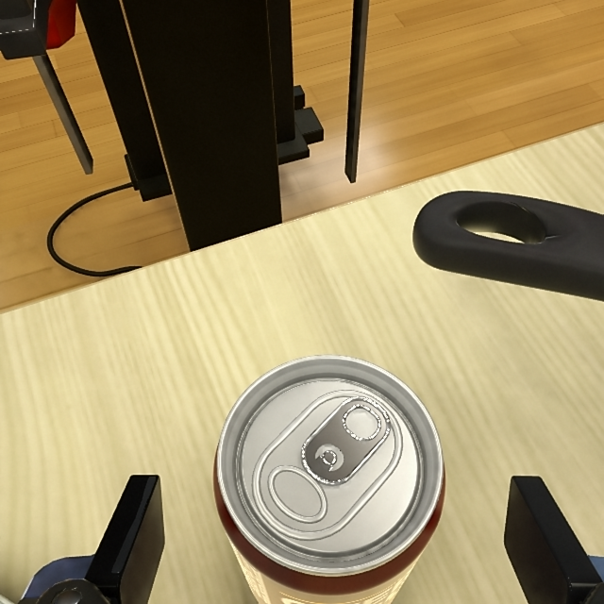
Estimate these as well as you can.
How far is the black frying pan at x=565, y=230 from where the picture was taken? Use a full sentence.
The image puts the black frying pan at x=565, y=230 at a depth of 8.3 in.
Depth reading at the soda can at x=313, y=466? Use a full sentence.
The soda can at x=313, y=466 has a depth from the camera of 6.1 in.
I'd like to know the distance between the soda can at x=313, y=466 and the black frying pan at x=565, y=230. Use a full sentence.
The 3D distance between the soda can at x=313, y=466 and the black frying pan at x=565, y=230 comes to 4.6 in.
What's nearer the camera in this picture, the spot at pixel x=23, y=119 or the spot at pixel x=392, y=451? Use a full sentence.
Depth-wise, of the spot at pixel x=23, y=119 and the spot at pixel x=392, y=451, the nearer is the spot at pixel x=392, y=451.
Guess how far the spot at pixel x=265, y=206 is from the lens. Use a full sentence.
The camera is separated from the spot at pixel x=265, y=206 by 25.5 in.
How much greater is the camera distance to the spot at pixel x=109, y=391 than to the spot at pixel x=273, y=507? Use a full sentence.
Measured from the camera, the spot at pixel x=109, y=391 sits behind the spot at pixel x=273, y=507 by 5.0 in.
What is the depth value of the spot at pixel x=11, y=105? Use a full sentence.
The depth of the spot at pixel x=11, y=105 is 57.5 in.
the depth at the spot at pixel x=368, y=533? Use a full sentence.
The spot at pixel x=368, y=533 lies at roughly 5.8 in from the camera.
